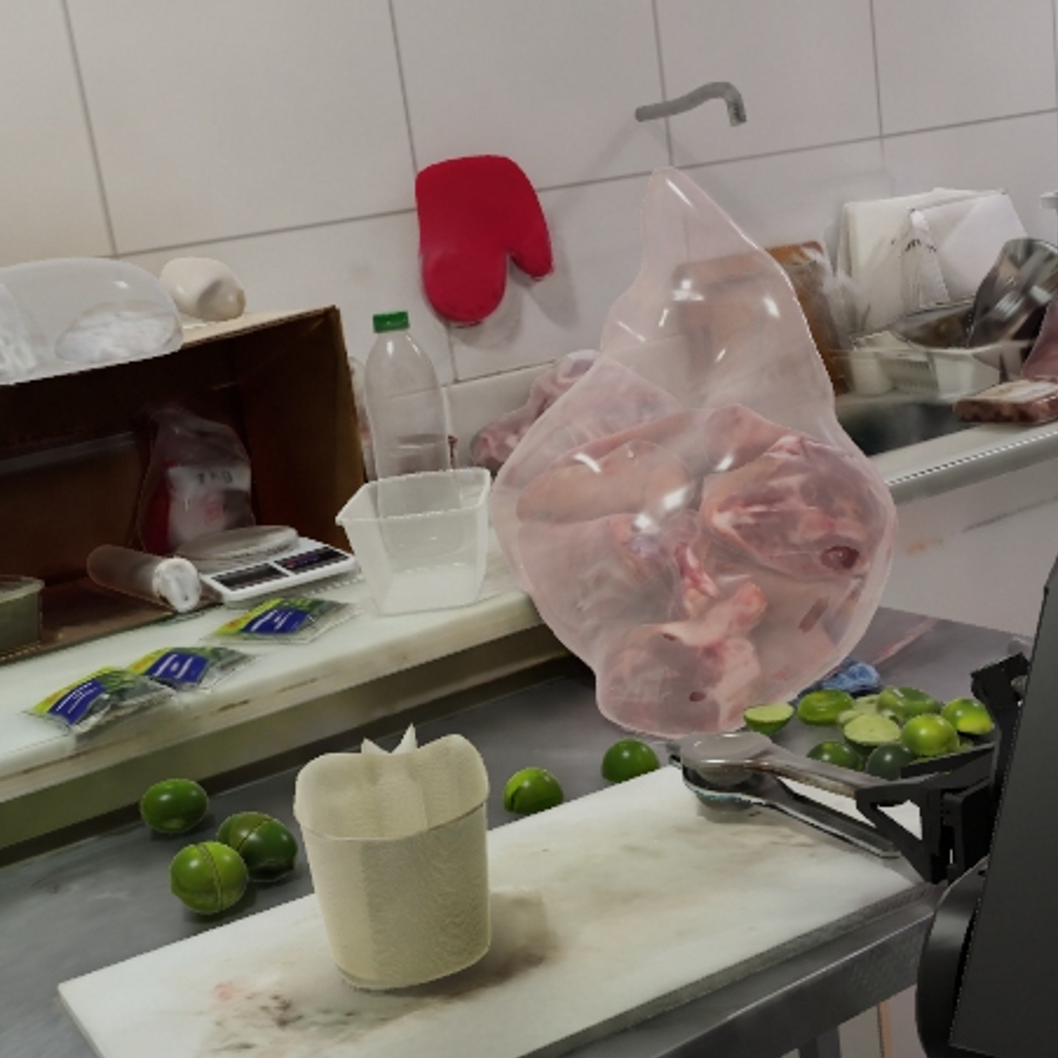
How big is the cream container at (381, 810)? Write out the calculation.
True size: about 15.9 cm
Edges: (378, 748), (438, 977)
Size in the image = sqrt((438 - 378)^2 + (977 - 748)^2) = 237 px
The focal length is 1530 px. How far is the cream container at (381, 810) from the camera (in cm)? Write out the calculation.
Depth = focal length * true size / size in the image = 1530 * 15.9 / 237 = 102.6 cm
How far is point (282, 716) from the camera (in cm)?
144.9
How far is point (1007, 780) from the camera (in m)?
0.624
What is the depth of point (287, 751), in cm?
145.0
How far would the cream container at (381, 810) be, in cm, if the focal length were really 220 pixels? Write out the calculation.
Depth = focal length * true size / size in the image = 220 * 15.9 / 237 = 14.8 cm
